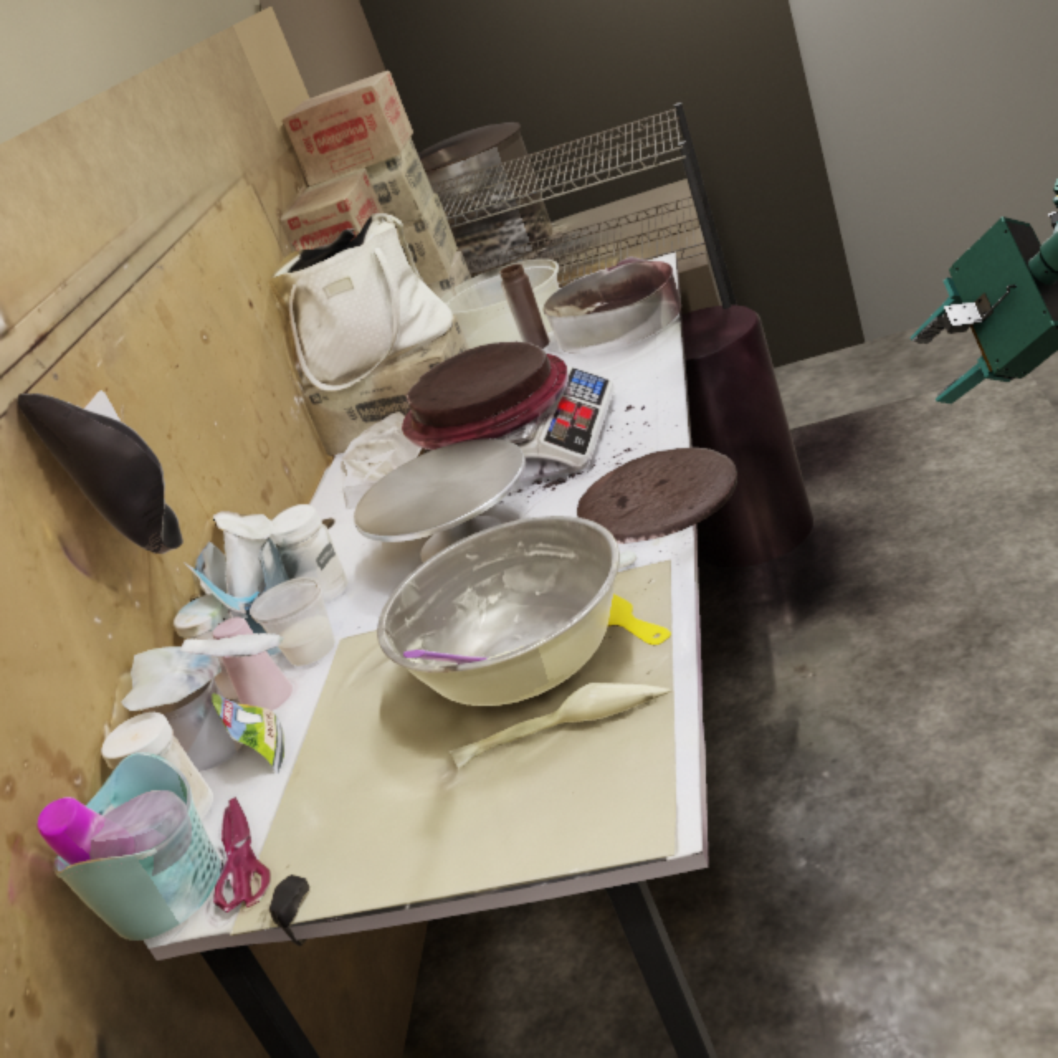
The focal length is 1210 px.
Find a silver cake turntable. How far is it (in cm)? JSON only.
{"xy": [414, 508], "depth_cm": 197.7}
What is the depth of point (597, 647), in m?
1.618
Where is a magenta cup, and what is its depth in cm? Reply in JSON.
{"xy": [65, 825], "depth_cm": 138.7}
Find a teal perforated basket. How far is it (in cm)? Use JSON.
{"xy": [126, 911], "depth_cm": 143.5}
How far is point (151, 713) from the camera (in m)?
1.634
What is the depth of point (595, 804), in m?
1.407
